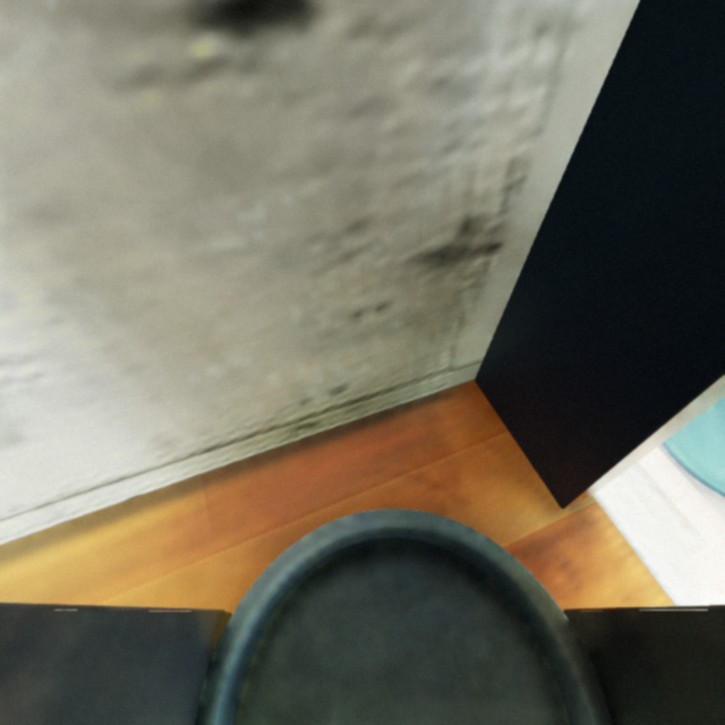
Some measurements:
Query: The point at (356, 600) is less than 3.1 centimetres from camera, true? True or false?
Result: false
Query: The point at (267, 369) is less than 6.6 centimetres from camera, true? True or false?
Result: false
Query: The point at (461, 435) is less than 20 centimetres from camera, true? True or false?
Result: true
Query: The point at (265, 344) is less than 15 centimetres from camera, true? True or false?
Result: true
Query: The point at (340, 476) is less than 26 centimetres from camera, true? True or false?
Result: true
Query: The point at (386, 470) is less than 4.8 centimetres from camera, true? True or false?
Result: false
